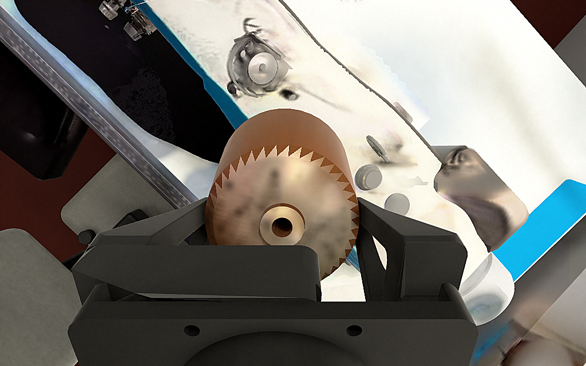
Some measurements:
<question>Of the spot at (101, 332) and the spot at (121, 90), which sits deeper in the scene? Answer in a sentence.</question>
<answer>Comparing the spot at (121, 90) and the spot at (101, 332), the more distant object is the spot at (121, 90).</answer>
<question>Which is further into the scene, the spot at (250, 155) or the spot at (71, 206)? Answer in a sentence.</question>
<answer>When the spot at (250, 155) and the spot at (71, 206) are compared by camera distance, the farther is the spot at (71, 206).</answer>
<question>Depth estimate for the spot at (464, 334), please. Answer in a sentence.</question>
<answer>The distance from the camera to the spot at (464, 334) is 10.0 cm.</answer>
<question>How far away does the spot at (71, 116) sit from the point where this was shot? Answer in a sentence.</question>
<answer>The camera is separated from the spot at (71, 116) by 62.4 cm.</answer>
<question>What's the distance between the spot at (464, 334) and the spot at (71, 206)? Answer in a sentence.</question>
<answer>distance from the spot at (464, 334) to the spot at (71, 206) is roughly 124.3 cm</answer>
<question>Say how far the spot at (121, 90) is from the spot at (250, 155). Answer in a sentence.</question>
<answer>The spot at (121, 90) and the spot at (250, 155) are 44.6 cm apart.</answer>
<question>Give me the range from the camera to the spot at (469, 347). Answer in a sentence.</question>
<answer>Along the camera's viewing axis, the spot at (469, 347) is 10.2 cm out.</answer>
